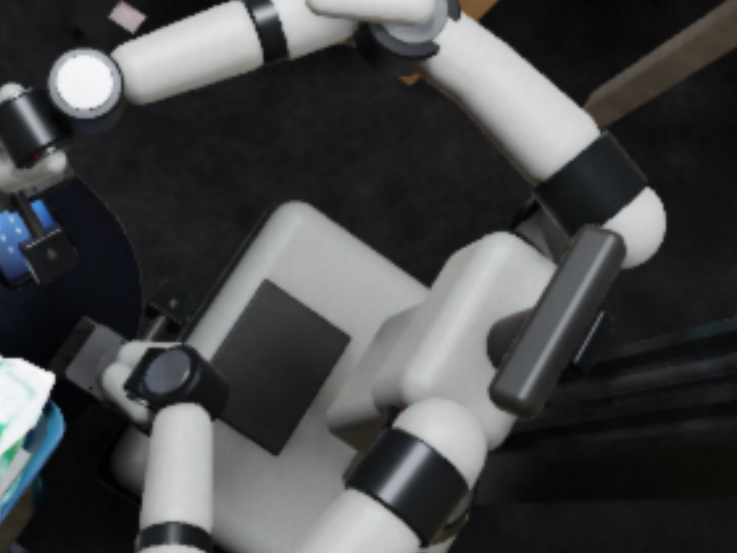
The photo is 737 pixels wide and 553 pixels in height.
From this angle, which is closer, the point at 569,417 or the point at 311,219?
the point at 569,417

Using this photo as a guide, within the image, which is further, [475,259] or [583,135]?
[475,259]

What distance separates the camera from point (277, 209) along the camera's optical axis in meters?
1.890

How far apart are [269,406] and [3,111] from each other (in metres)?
0.783

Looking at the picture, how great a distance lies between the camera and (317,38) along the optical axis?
1129mm

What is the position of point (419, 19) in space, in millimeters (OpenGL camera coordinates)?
(44, 218, -1111)

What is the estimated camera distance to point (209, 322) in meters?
1.815

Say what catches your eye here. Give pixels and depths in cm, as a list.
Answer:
- blue basket (48,441): 115.2 cm

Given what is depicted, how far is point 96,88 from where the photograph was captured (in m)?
1.083

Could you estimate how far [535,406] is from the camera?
104.3 cm

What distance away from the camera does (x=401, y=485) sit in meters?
1.039

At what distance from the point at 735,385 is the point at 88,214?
0.902m

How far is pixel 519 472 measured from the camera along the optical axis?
4.472 feet

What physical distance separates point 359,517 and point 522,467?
346mm

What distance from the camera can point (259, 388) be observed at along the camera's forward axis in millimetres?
1796

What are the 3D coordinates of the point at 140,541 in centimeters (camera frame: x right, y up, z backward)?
(-19.0, -22.2, -110.0)

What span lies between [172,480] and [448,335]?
0.904ft

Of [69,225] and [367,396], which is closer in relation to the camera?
[367,396]
